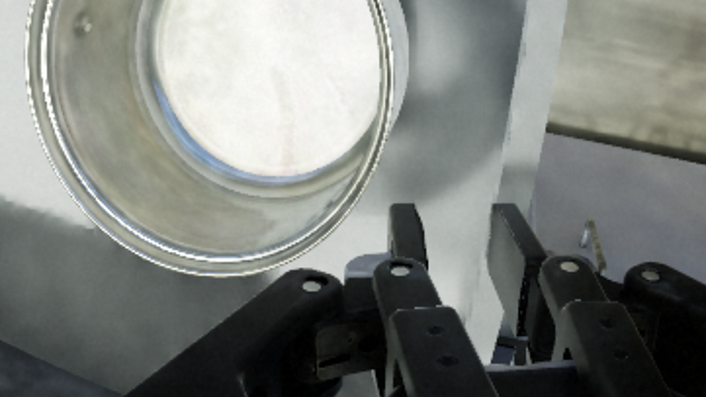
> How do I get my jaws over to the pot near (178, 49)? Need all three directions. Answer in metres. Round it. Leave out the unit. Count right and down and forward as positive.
[-0.12, -0.03, 0.18]
